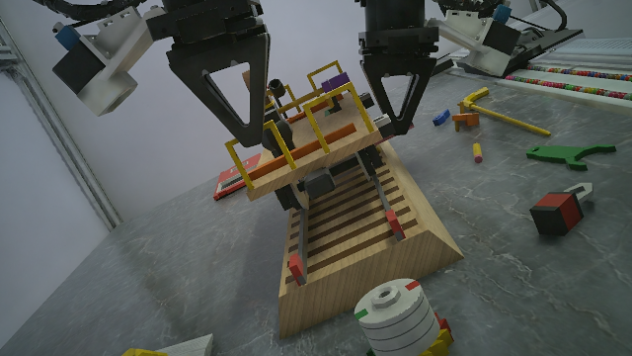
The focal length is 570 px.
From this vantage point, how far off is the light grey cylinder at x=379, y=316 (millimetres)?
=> 284 mm, roughly.
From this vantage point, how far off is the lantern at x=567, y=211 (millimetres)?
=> 339 mm, roughly.
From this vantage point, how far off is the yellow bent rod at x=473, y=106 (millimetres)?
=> 676 mm, roughly.
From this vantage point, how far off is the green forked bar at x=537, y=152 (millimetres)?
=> 460 mm, roughly.
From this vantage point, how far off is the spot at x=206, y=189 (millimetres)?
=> 1050 mm, roughly.
